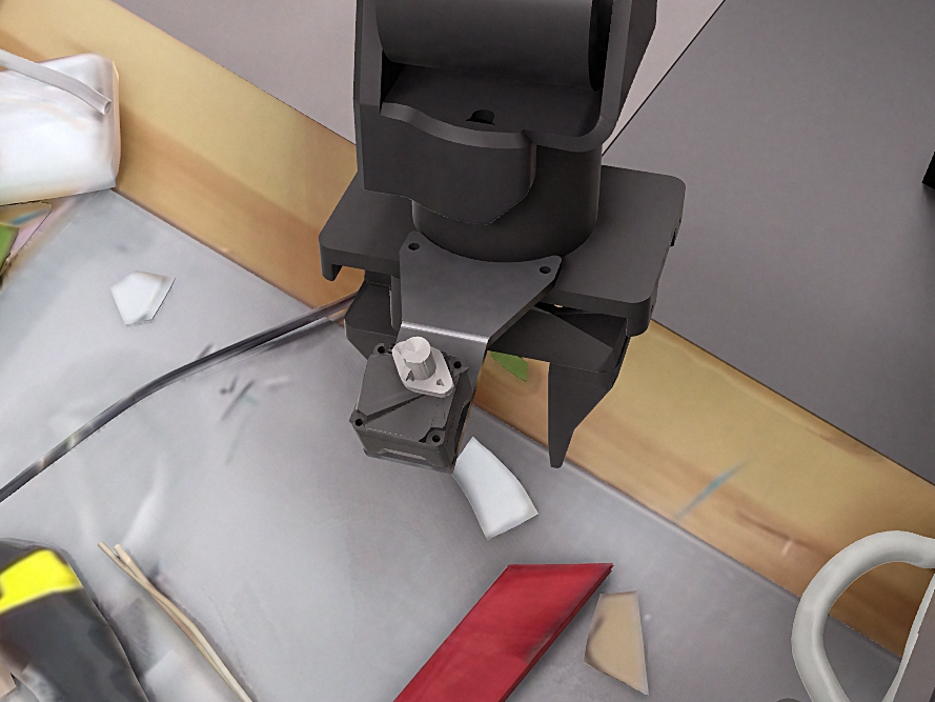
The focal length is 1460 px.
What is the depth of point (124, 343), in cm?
68.2
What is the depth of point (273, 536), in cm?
63.5
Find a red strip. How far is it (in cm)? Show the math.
Pixel: (450, 679)
Opposite edges: (437, 648), (499, 700)
Size in the image = √((499 − 437)² + (700 − 648)²) = 81 px
Actual size ≈ 3.3 cm
Depth = focal length × actual size / size in the image = 1460 × 3.3 / 81 = 59.5 cm
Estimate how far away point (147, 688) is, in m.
0.612
